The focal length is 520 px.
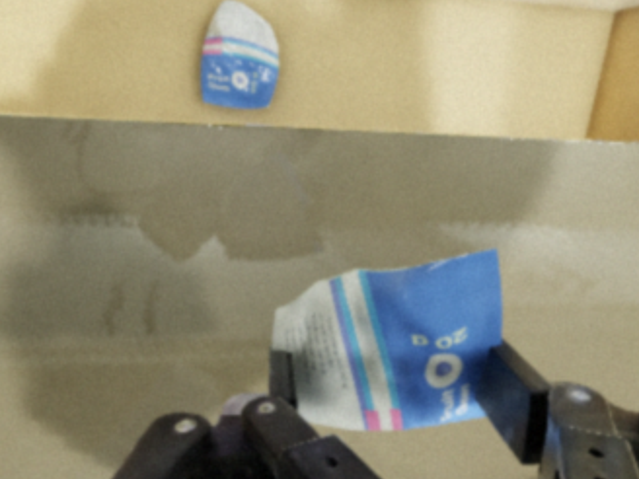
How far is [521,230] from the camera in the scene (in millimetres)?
296

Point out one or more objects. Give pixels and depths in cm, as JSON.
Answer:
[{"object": "snack pouch", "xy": [242, 37], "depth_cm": 38.7}]

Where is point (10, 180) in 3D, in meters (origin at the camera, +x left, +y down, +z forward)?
(0.137, -0.025, 0.225)

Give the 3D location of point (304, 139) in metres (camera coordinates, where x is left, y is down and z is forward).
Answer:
(0.008, -0.045, 0.255)

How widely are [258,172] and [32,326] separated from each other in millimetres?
133

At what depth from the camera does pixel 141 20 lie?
37.9 cm

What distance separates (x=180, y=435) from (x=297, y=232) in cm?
16.7

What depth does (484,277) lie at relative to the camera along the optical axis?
13.5 centimetres

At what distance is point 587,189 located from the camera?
0.300m

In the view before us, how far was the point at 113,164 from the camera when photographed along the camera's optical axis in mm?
235

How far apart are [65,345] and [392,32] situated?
1.076 ft

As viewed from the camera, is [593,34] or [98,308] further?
[593,34]

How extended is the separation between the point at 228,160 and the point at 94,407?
0.480 ft

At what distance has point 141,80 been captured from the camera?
0.387m

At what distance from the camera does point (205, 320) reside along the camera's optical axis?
26.2 cm

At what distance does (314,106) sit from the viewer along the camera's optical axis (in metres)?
0.423
